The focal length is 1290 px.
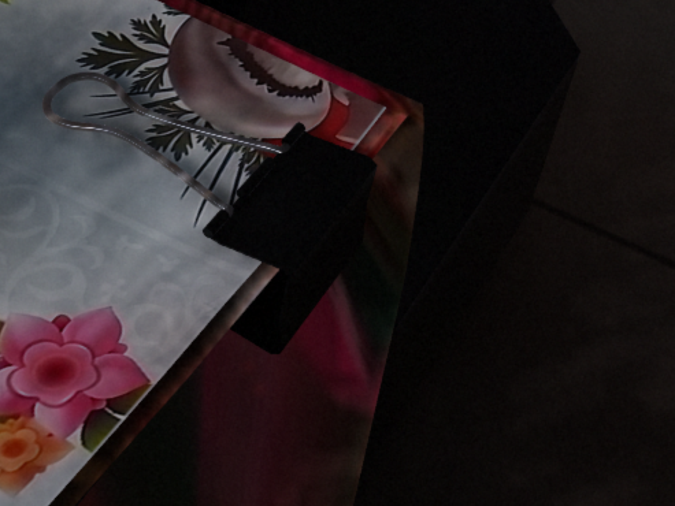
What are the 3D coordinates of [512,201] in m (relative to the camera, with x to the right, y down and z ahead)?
(0.158, -0.046, 1.162)

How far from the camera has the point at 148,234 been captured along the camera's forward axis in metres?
0.351

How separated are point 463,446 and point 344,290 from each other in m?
0.676

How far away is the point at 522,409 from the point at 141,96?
0.856m

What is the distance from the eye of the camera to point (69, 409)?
1.011ft

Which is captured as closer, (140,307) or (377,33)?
(140,307)

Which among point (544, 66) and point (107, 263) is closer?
point (107, 263)

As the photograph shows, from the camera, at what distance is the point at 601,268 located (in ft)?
4.322

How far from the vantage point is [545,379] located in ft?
3.987

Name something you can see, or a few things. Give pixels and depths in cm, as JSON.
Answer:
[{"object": "binder clip", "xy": [311, 192], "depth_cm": 36.2}]

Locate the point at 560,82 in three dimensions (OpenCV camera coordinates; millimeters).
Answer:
(193, -147, 1110)

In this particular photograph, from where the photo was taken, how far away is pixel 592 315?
1.274m

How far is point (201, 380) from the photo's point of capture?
61.7 centimetres

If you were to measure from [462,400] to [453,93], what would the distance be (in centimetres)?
29.1

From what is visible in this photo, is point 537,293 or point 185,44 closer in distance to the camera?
point 185,44

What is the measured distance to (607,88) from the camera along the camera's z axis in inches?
59.42

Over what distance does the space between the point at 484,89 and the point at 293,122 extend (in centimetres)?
72.1

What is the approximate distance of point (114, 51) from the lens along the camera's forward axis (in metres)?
0.399
